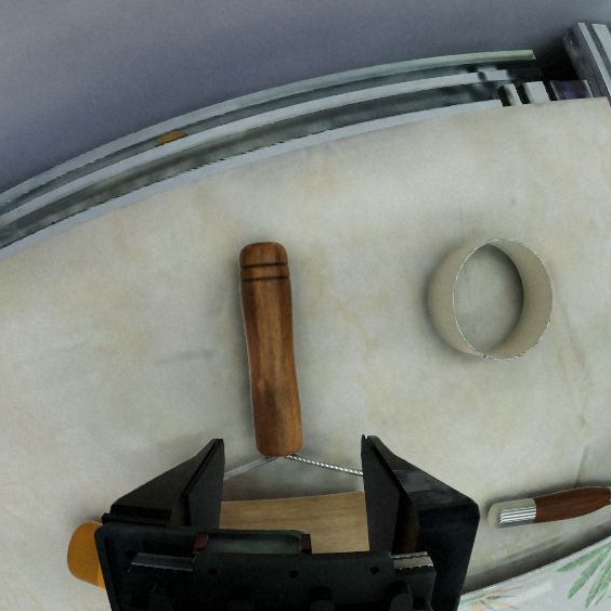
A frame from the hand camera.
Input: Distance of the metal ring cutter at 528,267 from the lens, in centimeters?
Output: It's 23 centimeters away.
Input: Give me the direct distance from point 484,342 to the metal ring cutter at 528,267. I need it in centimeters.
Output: Approximately 5 centimeters.
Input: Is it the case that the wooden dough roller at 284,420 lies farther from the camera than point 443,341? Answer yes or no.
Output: no
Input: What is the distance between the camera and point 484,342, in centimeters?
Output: Approximately 25 centimeters.
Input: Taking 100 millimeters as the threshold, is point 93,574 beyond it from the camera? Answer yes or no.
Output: yes
